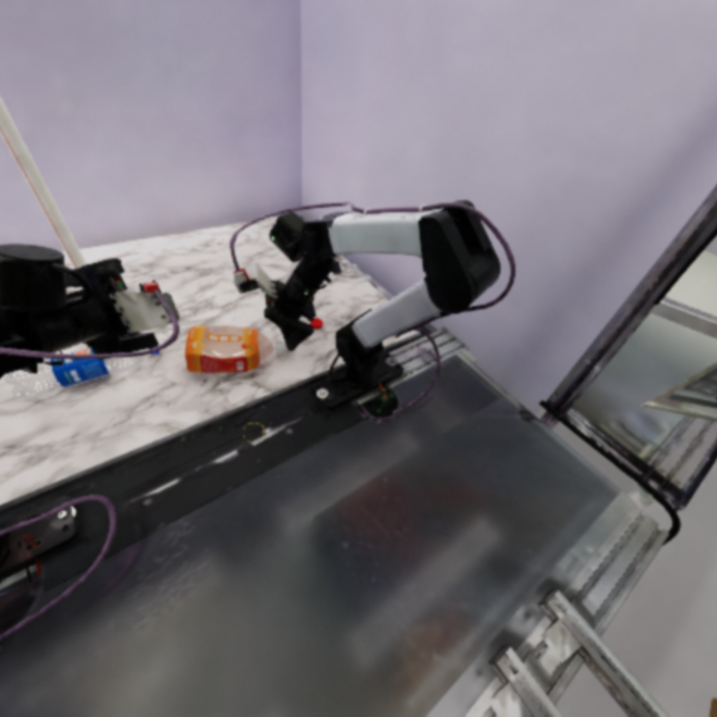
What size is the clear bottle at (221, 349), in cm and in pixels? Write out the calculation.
Physical span ≈ 17.5 cm
Endpoints: (185, 349), (276, 349)
Span in the image = 276 - 185 = 91 px
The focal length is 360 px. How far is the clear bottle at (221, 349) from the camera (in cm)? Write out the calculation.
Distance from the camera = focal length * physical span / span in the image = 360 * 17.5 / 91 = 69.2 cm
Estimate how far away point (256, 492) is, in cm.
58.3
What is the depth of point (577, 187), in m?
0.584
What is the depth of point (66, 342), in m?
0.440
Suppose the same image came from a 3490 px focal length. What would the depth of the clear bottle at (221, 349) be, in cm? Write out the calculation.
Distance from the camera = focal length * physical span / span in the image = 3490 * 17.5 / 91 = 671.2 cm
